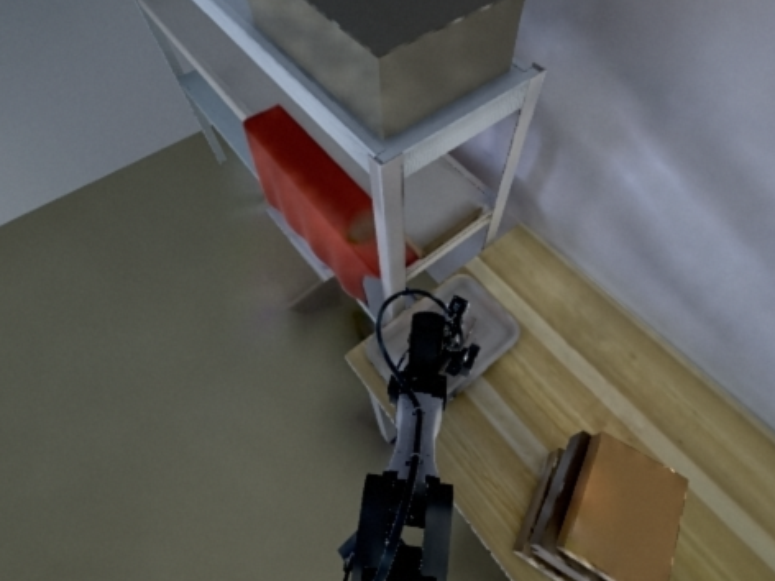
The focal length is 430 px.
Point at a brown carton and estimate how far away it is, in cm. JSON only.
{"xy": [575, 450], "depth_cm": 63.3}
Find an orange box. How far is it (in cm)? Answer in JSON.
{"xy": [631, 501], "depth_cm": 56.1}
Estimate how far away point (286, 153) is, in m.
1.083
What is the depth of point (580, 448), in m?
0.633
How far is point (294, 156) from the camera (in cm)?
107.8
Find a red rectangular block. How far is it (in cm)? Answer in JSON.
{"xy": [330, 202], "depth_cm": 99.8}
